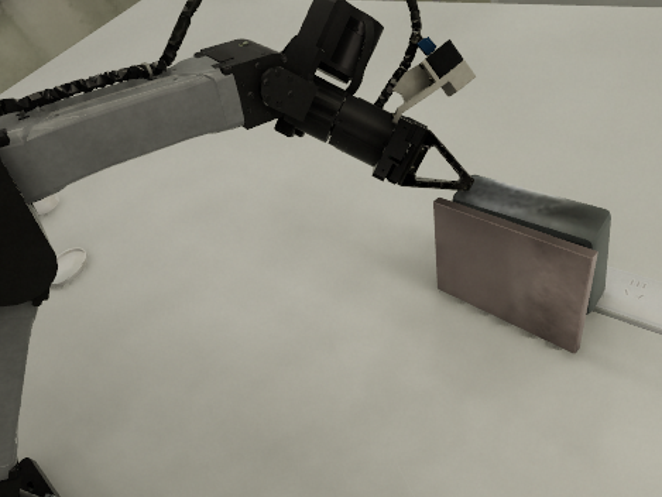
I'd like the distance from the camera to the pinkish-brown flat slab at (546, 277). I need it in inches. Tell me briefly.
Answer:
Close to 19.5 inches.
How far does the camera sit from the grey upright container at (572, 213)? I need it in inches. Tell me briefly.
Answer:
Estimated at 19.0 inches.
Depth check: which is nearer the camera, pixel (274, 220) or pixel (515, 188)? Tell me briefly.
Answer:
Pretty sure it's pixel (515, 188).
